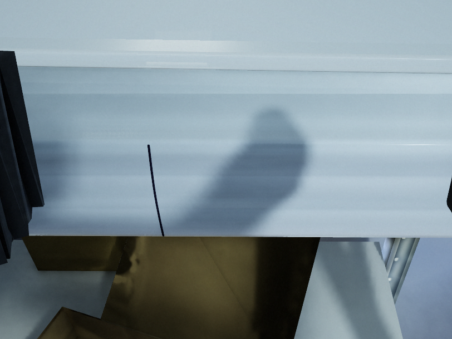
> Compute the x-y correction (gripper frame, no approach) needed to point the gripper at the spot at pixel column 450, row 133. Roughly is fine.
Aligning the claw with the spot at pixel column 450, row 133 in the gripper frame takes 7cm to the right and 3cm down.
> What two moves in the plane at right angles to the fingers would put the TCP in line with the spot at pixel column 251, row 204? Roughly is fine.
0cm to the right and 6cm down in the gripper's own frame.
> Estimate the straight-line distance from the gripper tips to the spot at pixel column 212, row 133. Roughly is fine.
8cm away.
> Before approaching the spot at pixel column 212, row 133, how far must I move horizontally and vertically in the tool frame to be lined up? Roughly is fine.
The in-plane displacement from the gripper axis to the spot at pixel column 212, row 133 amounts to 1cm to the left and 3cm down.
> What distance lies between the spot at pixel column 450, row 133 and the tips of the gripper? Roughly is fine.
Roughly 10cm.
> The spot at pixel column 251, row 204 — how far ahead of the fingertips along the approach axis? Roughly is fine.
7cm more.
